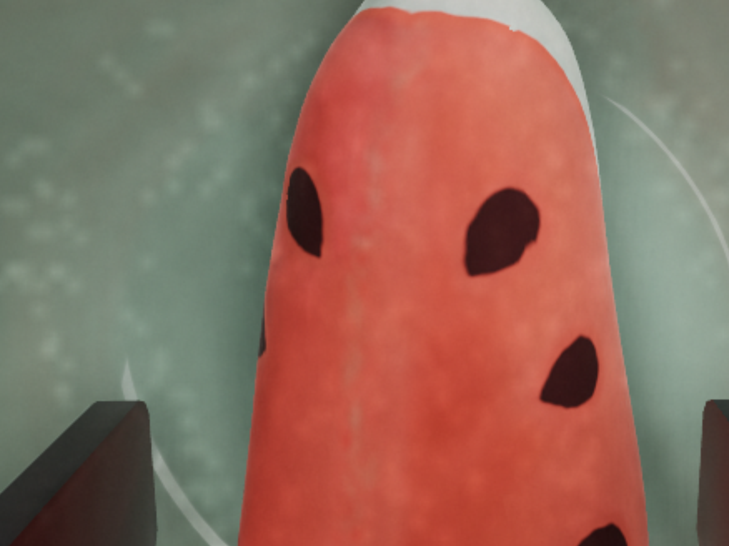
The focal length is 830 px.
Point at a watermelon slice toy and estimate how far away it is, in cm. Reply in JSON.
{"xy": [376, 382], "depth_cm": 9.0}
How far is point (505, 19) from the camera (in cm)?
8.8
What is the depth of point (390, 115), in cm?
8.7
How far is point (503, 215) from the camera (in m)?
0.09
